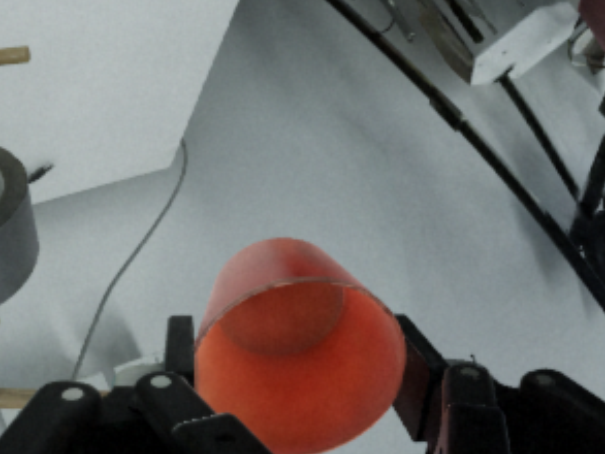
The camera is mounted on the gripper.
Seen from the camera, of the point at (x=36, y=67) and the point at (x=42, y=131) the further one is the point at (x=42, y=131).
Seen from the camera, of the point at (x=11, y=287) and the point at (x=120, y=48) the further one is the point at (x=120, y=48).
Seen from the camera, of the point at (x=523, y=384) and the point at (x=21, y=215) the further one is the point at (x=21, y=215).
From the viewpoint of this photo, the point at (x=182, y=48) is 58.4 centimeters away.
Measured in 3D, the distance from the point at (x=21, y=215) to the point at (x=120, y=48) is 31.6 centimeters.
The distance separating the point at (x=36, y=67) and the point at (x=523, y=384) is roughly 50.5 centimeters.
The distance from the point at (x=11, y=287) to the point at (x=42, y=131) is 36.8 centimeters.
